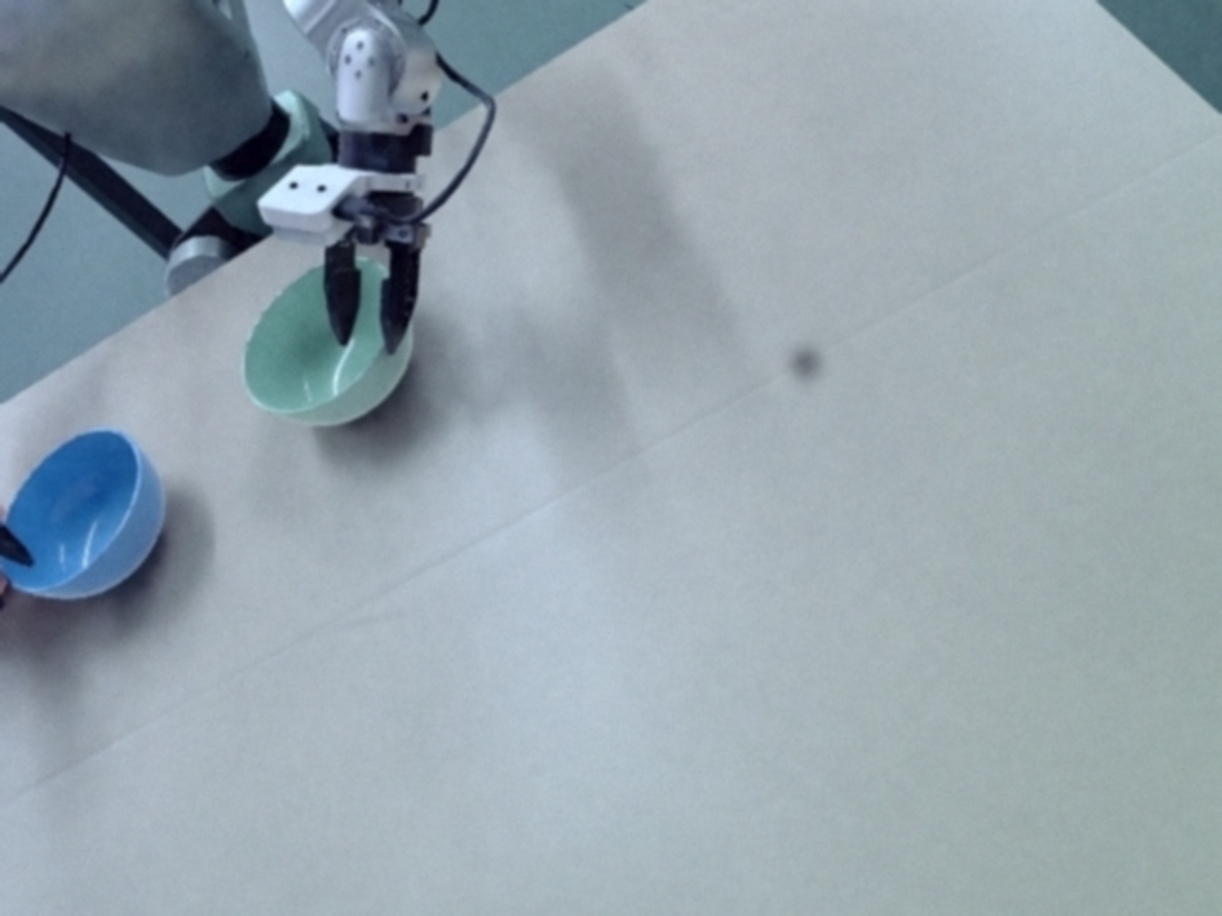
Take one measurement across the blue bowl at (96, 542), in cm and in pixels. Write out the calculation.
Physical size ≈ 13.1 cm
Edge pixels: (15, 588), (147, 456)
Apparent size = √((147 − 15)² + (588 − 456)²) = 187 px
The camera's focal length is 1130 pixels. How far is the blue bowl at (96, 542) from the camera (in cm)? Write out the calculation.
Depth = focal length × physical size / apparent size = 1130 × 13.1 / 187 = 79.2 cm
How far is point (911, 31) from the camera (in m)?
0.787
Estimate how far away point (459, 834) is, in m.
0.637
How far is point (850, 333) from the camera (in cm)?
68.9
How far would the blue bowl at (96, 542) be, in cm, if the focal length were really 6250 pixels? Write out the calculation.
Depth = focal length × physical size / apparent size = 6250 × 13.1 / 187 = 437.8 cm
